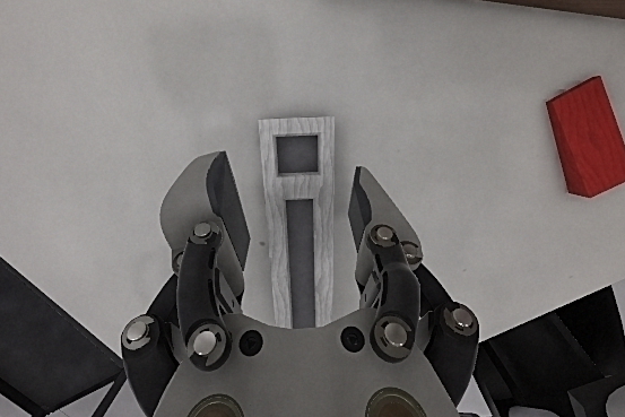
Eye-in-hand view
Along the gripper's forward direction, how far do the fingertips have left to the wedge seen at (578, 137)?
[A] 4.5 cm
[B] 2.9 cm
B
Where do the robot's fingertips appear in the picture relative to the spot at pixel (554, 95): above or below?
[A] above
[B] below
B
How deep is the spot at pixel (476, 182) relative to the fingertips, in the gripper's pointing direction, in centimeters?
2.3 cm.
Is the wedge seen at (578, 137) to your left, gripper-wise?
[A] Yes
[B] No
B
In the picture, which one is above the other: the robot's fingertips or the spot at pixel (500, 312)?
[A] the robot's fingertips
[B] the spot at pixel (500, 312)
A
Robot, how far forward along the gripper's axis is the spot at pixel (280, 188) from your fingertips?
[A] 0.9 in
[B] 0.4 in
B
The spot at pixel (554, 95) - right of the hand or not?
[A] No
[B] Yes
B
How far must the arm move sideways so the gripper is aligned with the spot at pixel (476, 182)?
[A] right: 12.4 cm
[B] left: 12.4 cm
A
